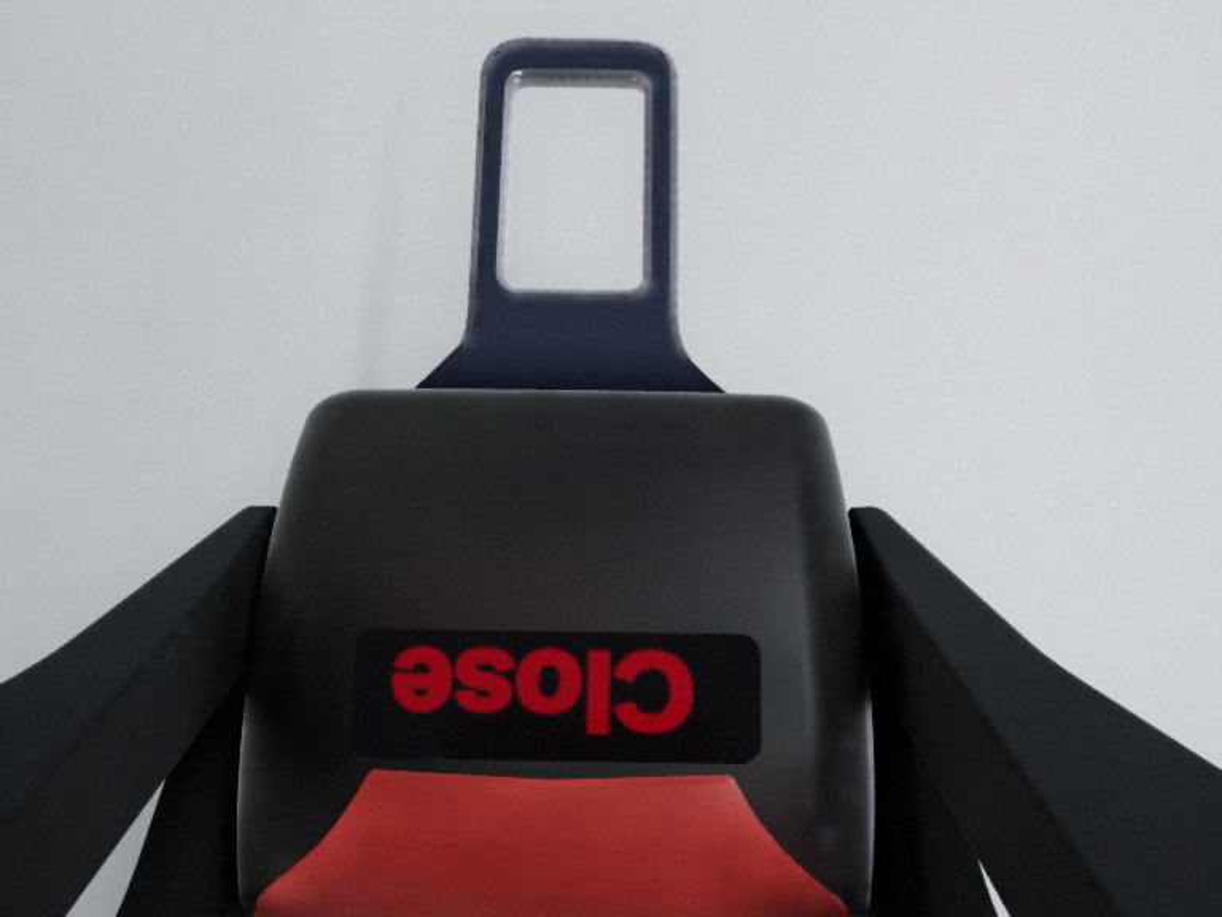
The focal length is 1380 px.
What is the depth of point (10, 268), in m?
0.201
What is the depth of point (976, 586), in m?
0.188
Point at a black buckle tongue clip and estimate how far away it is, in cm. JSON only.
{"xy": [646, 600], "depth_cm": 10.4}
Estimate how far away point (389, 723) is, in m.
0.101
